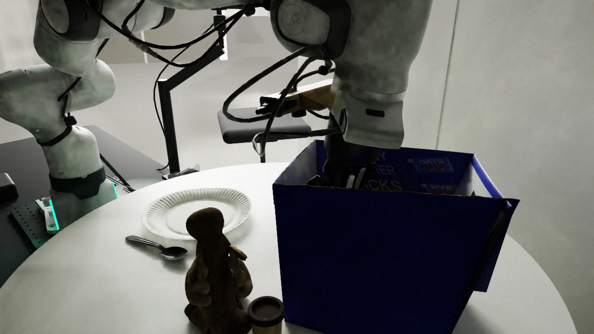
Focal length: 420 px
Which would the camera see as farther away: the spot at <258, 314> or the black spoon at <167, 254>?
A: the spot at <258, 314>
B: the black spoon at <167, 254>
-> B
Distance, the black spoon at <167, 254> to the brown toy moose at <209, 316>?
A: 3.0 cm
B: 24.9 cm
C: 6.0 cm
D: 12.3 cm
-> B
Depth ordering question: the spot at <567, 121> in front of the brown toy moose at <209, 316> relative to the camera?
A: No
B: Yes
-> A
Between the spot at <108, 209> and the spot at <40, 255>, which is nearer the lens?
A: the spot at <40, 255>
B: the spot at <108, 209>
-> A
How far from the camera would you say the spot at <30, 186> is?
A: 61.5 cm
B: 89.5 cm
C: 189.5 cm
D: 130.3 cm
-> D
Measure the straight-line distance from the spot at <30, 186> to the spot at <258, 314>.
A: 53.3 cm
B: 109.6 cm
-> B
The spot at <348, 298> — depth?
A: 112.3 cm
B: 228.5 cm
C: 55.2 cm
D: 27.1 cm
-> C
